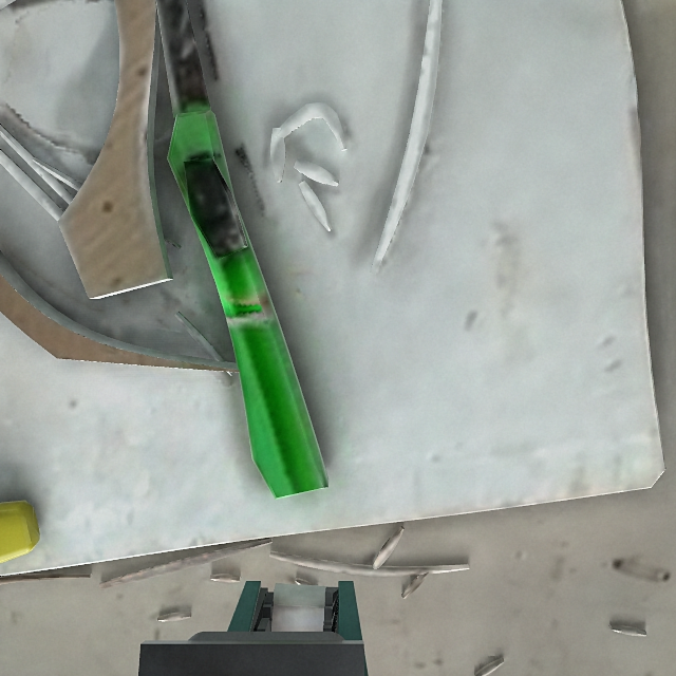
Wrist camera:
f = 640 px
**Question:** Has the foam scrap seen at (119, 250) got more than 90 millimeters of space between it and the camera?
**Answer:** yes

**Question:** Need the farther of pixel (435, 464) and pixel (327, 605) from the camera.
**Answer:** From the camera's viewpoint, the farther of pixel (435, 464) and pixel (327, 605) is pixel (435, 464).

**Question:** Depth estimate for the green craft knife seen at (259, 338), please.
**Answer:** The camera depth at the green craft knife seen at (259, 338) is 184 millimeters.

